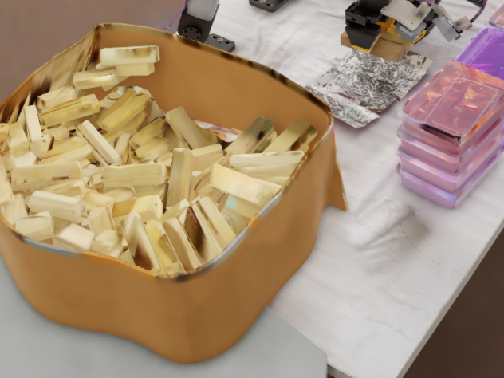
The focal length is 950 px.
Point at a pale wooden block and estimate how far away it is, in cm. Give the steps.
Position in the image: (50, 171)
Edge pixels: (11, 178), (80, 171)
Span in pixels = √((80 − 11)² + (178 − 171)²) = 69 px
True span ≈ 11.1 cm
Distance = focal length × true span / span in pixels = 950 × 11.1 / 69 = 152.8 cm
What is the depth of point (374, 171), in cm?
163.4
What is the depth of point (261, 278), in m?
1.399
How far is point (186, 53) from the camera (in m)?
1.698
